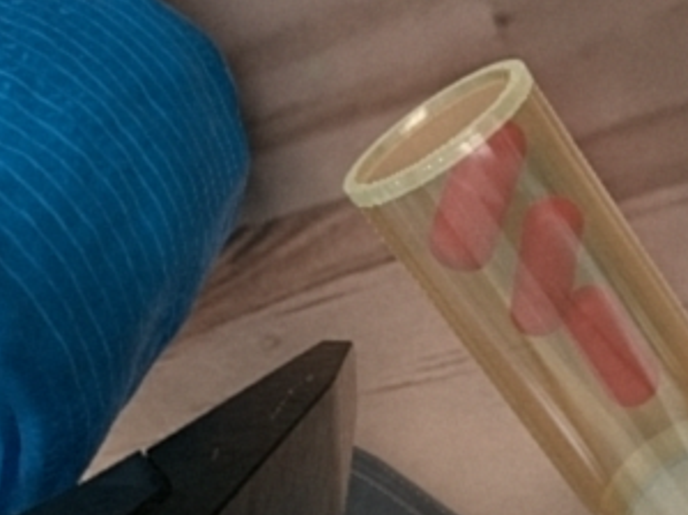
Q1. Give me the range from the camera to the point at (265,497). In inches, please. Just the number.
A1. 3

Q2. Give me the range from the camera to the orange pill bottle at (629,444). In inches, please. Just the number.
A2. 4

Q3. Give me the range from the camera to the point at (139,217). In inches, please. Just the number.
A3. 4

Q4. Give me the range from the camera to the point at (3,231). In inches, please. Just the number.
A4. 3

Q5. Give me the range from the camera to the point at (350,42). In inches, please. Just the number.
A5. 4

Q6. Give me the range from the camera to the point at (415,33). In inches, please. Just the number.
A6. 4

